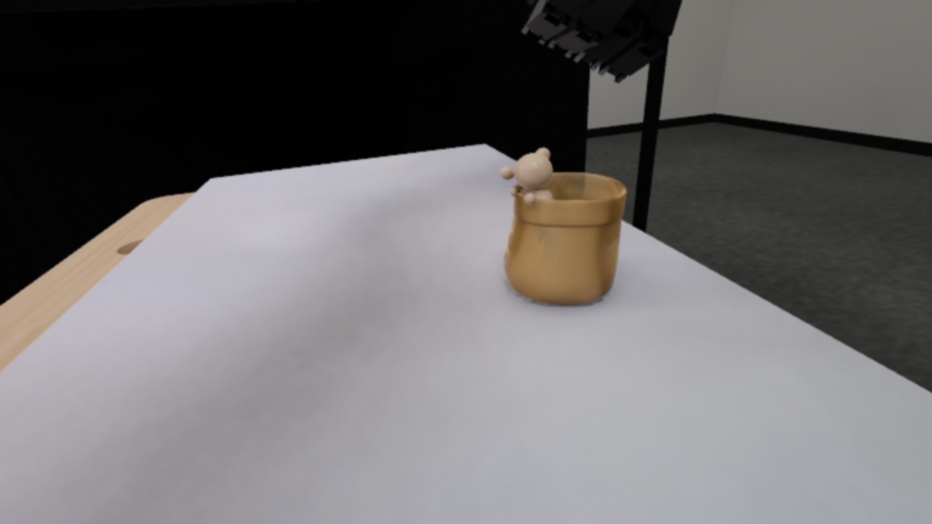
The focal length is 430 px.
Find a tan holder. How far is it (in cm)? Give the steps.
Pixel: (563, 229)
Opposite edges: (512, 221), (620, 235)
Size in the image = √((620 - 512)² + (235 - 221)²) = 109 px
Actual size ≈ 7.4 cm
Distance from the camera = focal length × actual size / size in the image = 430 × 7.4 / 109 = 29.2 cm
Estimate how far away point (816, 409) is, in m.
0.206
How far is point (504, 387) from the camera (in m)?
0.234
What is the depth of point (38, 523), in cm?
18.1
